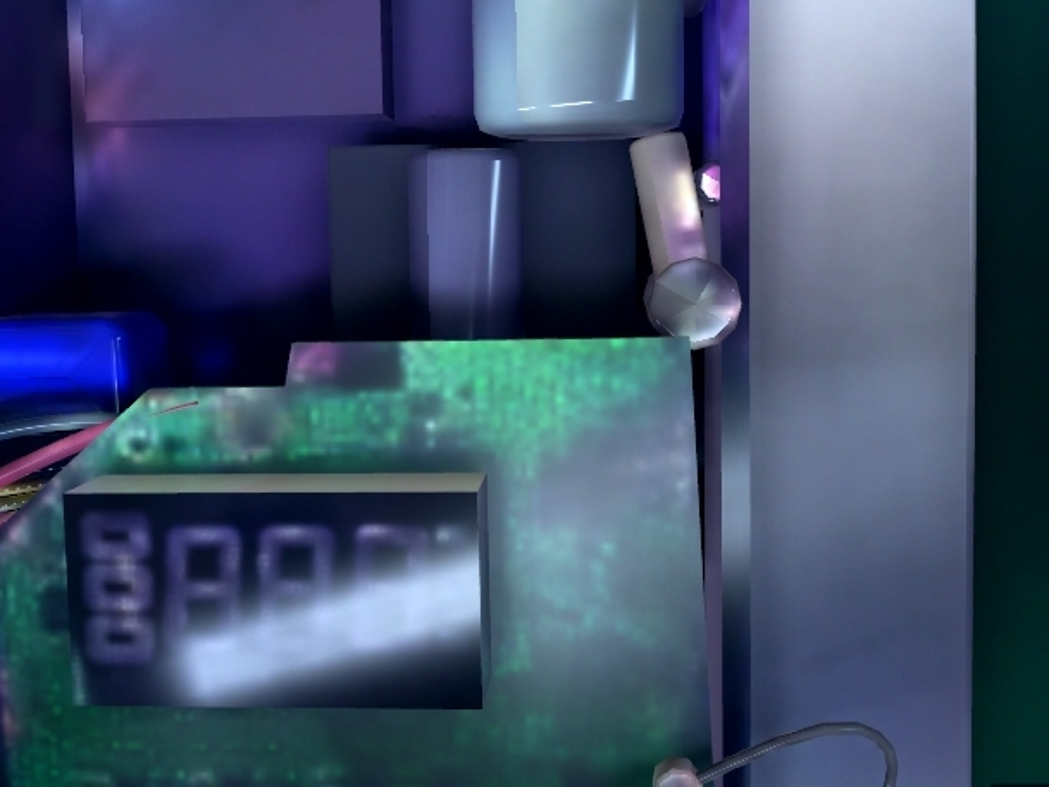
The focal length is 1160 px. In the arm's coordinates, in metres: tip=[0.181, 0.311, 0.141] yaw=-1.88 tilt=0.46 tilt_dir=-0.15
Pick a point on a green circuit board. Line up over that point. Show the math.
Green circuit board: at (445, 567)
Spot straight below the gripper: (524, 612)
Gap right in the image ≈ -0.008 m
Gap up in the image ≈ 0.008 m
Image right, in the arm's axes = (cos(yaw), sin(yaw)) = (cos(-1.88), sin(-1.88)) = (-0.304, -0.953)
Image up, in the arm's axes = (-sin(yaw), cos(yaw)) = (0.953, -0.304)
Move = gap right * image right + gap up * image up = -0.008 * (-0.304, -0.953) + 0.008 * (0.953, -0.304) = (0.010, 0.005) m
Target = tip + move = (0.181, 0.311) + (0.010, 0.005) = (0.191, 0.316) m
Length of the move = sqrt(0.010^2 + 0.005^2) = 0.011 m
Lined up before the move (within 0.02 m)? 0.011 < 0.02, so yes
